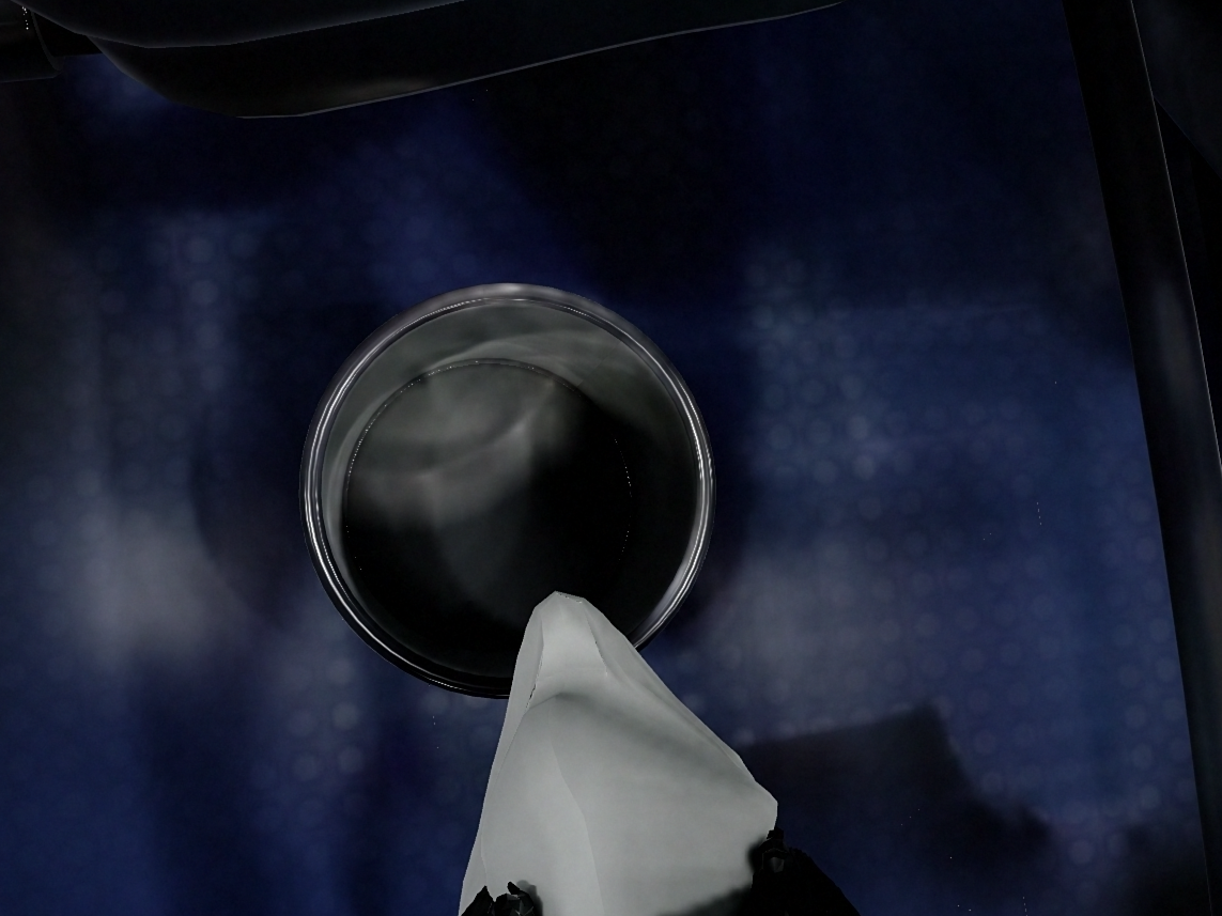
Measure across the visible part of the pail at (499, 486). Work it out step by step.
Actual size ≈ 24.1 cm
Opposite edges: (309, 554), (702, 415)
Size in pixels = sqrt((702 - 309)^2 + (554 - 415)^2) = 417 px
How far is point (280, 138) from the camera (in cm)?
98.6
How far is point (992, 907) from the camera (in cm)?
101.6
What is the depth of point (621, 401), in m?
0.904
